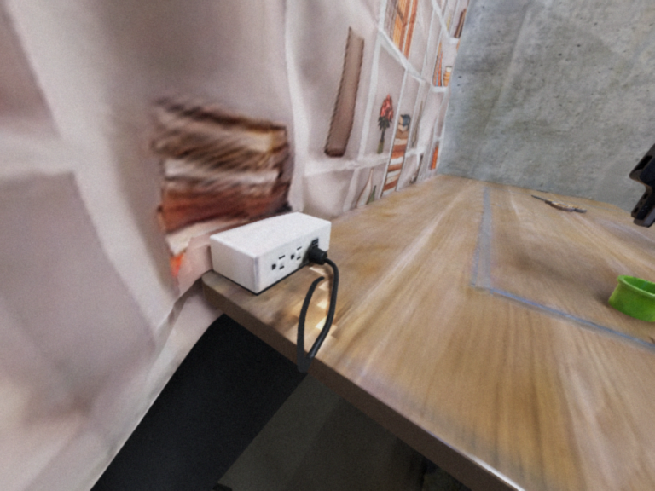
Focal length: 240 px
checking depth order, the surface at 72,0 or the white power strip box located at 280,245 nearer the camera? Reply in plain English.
The surface at 72,0 is closer.
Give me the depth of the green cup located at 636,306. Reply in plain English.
I'd say 27.9 centimeters.
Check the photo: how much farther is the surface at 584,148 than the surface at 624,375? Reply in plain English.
86.8 centimeters.
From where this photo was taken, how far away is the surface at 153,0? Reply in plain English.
15.3 centimeters from the camera.
